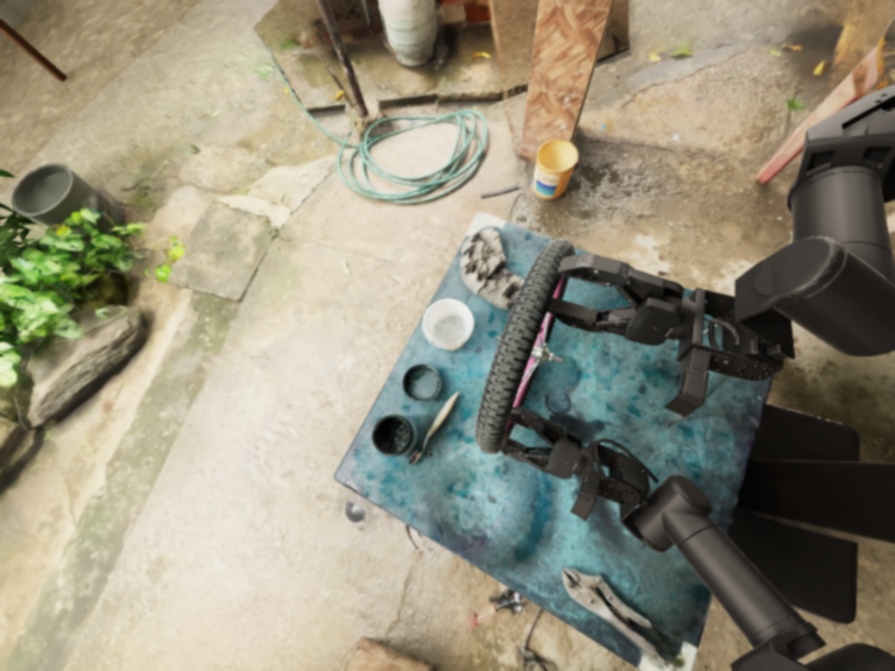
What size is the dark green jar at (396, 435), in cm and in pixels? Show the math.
Real size ~ 9.6 cm
Edge pixels: (372, 435), (416, 435)
Size in pixels = 416 - 372 = 44 px
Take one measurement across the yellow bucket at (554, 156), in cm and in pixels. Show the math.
Real size ~ 17.5 cm
Edge pixels: (536, 160), (569, 176)
Size in pixels = sqrt((569 - 536)**2 + (176 - 160)**2) = 37 px
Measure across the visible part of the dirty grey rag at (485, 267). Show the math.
Real size ~ 21.7 cm
Edge pixels: (469, 237), (508, 308)
Size in pixels = sqrt((508 - 469)**2 + (308 - 237)**2) = 81 px
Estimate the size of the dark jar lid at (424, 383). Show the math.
Real size ~ 9.3 cm
Edge pixels: (404, 374), (439, 391)
Size in pixels = sqrt((439 - 404)**2 + (391 - 374)**2) = 39 px
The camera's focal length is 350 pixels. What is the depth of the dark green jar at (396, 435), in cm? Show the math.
Depth = focal length * real size / size in pixels = 350 * 9.6 / 44 = 76.4 cm
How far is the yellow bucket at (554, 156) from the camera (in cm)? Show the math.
Depth = focal length * real size / size in pixels = 350 * 17.5 / 37 = 165.5 cm
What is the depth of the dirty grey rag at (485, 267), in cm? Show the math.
Depth = focal length * real size / size in pixels = 350 * 21.7 / 81 = 93.8 cm
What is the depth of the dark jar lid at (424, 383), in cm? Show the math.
Depth = focal length * real size / size in pixels = 350 * 9.3 / 39 = 83.5 cm
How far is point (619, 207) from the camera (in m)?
1.723
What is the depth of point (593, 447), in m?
0.664
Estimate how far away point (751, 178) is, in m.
1.694
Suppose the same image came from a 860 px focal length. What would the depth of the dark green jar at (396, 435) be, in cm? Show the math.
Depth = focal length * real size / size in pixels = 860 * 9.6 / 44 = 187.6 cm
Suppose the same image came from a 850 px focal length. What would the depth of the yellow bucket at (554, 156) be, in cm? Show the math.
Depth = focal length * real size / size in pixels = 850 * 17.5 / 37 = 402.0 cm
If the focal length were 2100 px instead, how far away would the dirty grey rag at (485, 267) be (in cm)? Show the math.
Depth = focal length * real size / size in pixels = 2100 * 21.7 / 81 = 562.6 cm
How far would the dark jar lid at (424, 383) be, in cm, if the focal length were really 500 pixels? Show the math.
Depth = focal length * real size / size in pixels = 500 * 9.3 / 39 = 119.2 cm
